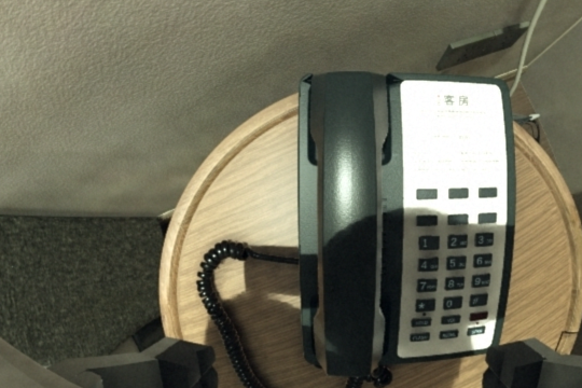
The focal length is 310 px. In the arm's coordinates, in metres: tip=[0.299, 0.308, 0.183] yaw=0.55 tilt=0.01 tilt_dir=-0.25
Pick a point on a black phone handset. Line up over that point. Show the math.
Black phone handset: at (350, 349)
Spot straight below the gripper: (349, 295)
Gap right in the picture ≈ 0.001 m
Gap up in the picture ≈ -0.038 m
Picture right, in the arm's axes = (cos(yaw), sin(yaw)) = (cos(0.55), sin(0.55)) = (0.853, 0.523)
Picture up, in the arm's axes = (-sin(yaw), cos(yaw)) = (-0.523, 0.853)
Move = gap right × picture right + gap up × picture up = 0.001 × (0.853, 0.523) + (-0.038) × (-0.523, 0.853) = (0.021, -0.032) m
Goal = tip + move = (0.299, 0.308) + (0.021, -0.032) = (0.320, 0.276) m
Distance to move = √(0.021² + (-0.032)²) = 0.038 m
Lined up to begin with (within 0.02 m)? 0.038 ≥ 0.02, so no
